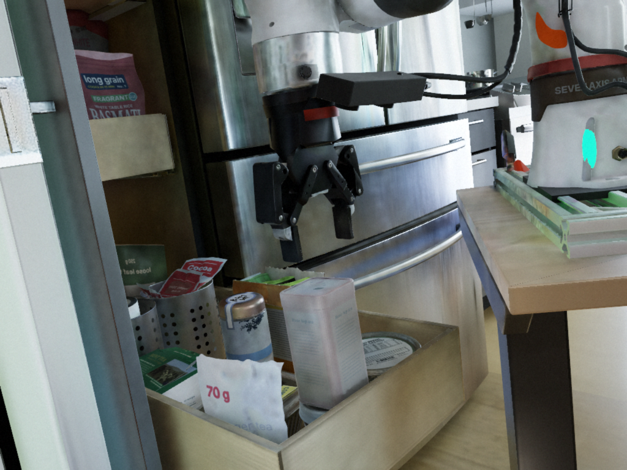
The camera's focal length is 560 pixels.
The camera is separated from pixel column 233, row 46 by 39.2 inches.
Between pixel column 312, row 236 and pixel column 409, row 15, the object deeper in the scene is pixel column 312, row 236.
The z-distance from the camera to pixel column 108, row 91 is 39.4 inches.
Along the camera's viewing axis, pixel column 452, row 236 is 57.7 inches out.
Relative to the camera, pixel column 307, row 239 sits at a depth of 44.6 inches.
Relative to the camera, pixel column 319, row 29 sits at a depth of 20.4 inches.
